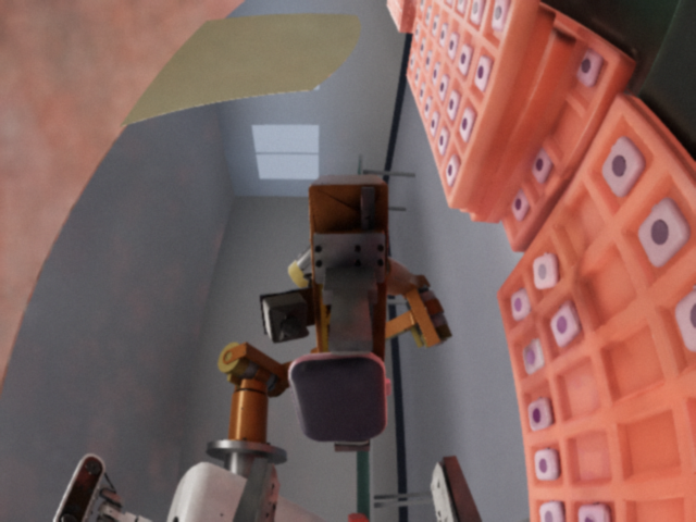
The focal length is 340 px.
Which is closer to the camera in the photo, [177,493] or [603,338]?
[603,338]

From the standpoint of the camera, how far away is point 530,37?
0.280 meters

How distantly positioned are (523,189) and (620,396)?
33.3 centimetres

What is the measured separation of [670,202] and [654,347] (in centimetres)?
10.9

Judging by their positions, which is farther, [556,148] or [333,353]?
[556,148]

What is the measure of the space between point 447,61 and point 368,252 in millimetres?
466

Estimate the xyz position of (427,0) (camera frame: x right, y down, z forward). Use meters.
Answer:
(0.169, -0.552, 0.561)

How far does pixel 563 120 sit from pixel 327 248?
1.262 ft

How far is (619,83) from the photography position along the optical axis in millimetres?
246

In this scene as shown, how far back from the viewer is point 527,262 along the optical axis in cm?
37.7

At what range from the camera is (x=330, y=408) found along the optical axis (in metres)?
0.127

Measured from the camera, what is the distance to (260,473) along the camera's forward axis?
0.293ft

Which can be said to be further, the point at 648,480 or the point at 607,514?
the point at 607,514

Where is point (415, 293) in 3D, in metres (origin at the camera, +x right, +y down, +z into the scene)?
(0.132, 0.062, 0.649)

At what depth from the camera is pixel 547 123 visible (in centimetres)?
36.6

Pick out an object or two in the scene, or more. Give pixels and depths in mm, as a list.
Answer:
- watch [324,400]: 125 mm

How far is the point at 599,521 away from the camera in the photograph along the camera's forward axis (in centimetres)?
17.8

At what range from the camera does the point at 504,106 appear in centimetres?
35.4
